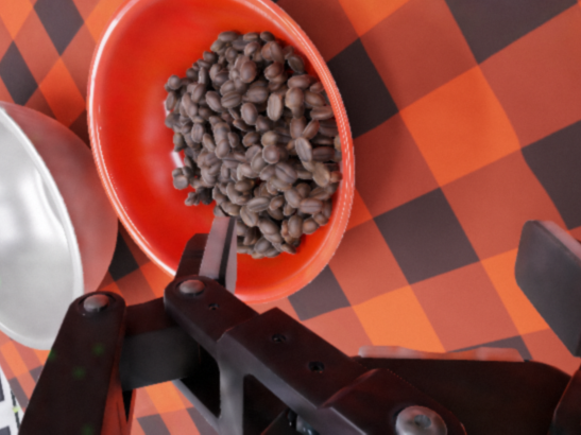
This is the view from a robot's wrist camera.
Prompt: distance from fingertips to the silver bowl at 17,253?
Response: My estimate: 36.5 cm.

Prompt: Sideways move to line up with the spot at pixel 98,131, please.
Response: Looks like 13.2 cm to the left.

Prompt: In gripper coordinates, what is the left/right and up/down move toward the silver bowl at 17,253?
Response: To center the silver bowl at 17,253 on the tool axis, the gripper moves 25.1 cm to the left and 13.9 cm down.

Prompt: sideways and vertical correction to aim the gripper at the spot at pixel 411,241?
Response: 3.9 cm to the right and 4.8 cm down in the gripper's own frame.

